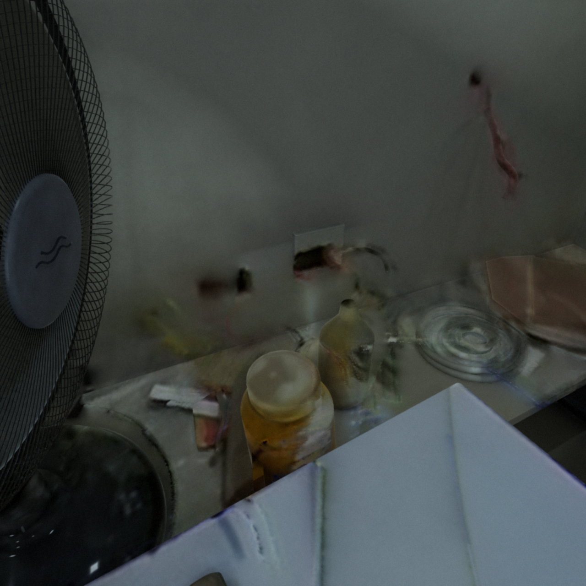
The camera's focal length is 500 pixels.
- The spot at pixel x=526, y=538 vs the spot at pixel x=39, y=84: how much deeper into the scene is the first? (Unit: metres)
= 0.067
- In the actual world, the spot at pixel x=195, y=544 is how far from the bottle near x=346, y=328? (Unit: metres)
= 0.368
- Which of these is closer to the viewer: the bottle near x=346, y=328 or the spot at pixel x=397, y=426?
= spot at pixel x=397, y=426
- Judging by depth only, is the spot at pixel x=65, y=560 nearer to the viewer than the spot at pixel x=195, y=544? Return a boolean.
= False
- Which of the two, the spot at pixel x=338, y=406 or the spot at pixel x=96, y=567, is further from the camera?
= spot at pixel x=338, y=406
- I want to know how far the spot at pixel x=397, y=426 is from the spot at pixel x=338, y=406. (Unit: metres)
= 0.279
